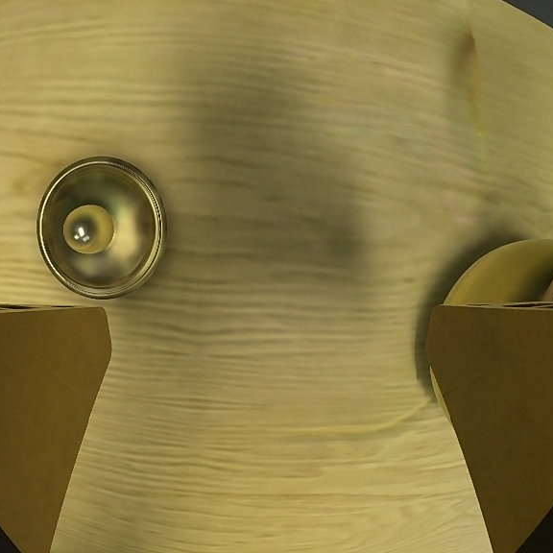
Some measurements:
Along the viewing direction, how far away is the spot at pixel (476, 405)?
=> Around 6.7 cm.
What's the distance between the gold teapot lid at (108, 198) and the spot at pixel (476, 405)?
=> Around 17.5 cm.
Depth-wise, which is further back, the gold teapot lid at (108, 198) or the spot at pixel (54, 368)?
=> The gold teapot lid at (108, 198).
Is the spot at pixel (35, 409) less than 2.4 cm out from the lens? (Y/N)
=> N.
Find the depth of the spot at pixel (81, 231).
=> Around 14.8 cm.
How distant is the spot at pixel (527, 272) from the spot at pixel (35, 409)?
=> Around 18.8 cm.
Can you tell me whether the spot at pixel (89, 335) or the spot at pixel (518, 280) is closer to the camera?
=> The spot at pixel (89, 335).
